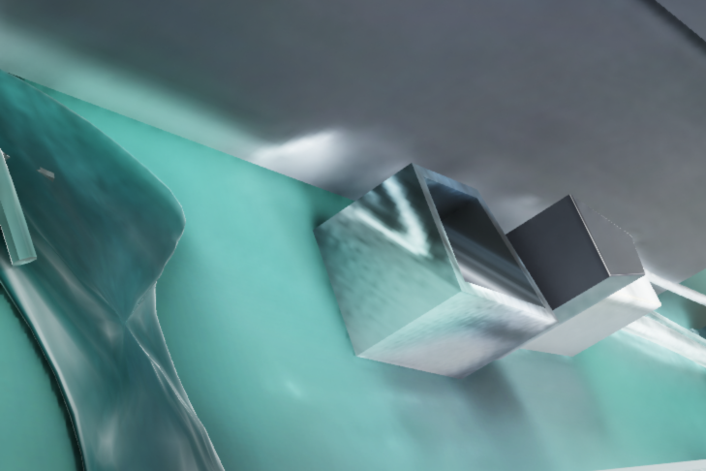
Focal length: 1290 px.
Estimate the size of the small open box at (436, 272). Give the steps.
Real span ≈ 7.6 cm
Endpoints: (346, 328), (503, 231)
Span in pixels = sqrt((503 - 346)^2 + (328 - 231)^2) = 185 px
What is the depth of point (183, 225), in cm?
43.1
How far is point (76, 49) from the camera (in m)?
0.408
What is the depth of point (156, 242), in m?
0.411
